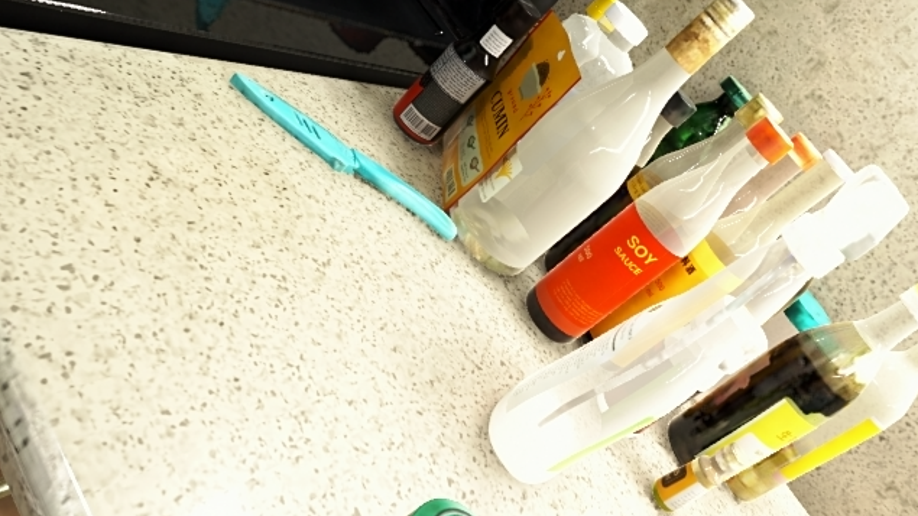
What is the real-world size of the sauce bottle at (672, 211) at its longest?
=> At its longest, the sauce bottle at (672, 211) measures roughly 8.8 inches.
What is the real-world size of the small dark sauce bottle at (479, 57) at its longest?
=> At its longest, the small dark sauce bottle at (479, 57) measures roughly 5.1 inches.
Can you tell how far the sauce bottle at (672, 211) is from the camera?
=> The z-distance from the camera to the sauce bottle at (672, 211) is 20.5 inches.
The frosted glass bottle at (586, 132) is how far from the camera?
=> The distance between the lens and the frosted glass bottle at (586, 132) is 20.8 inches.
